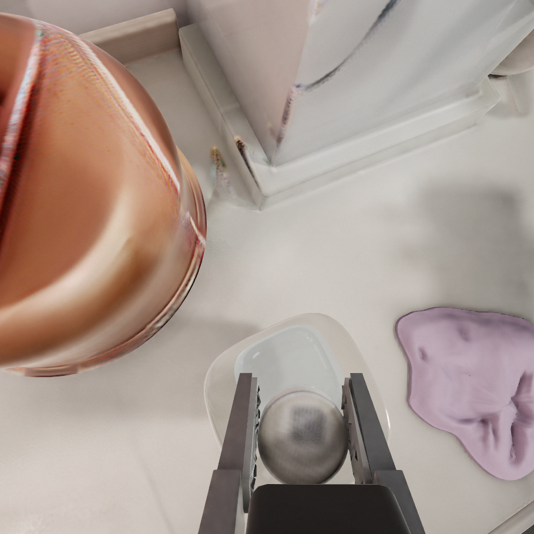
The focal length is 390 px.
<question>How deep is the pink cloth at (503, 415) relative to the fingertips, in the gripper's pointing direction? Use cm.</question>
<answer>about 16.4 cm</answer>
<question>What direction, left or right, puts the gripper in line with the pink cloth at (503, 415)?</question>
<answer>right</answer>
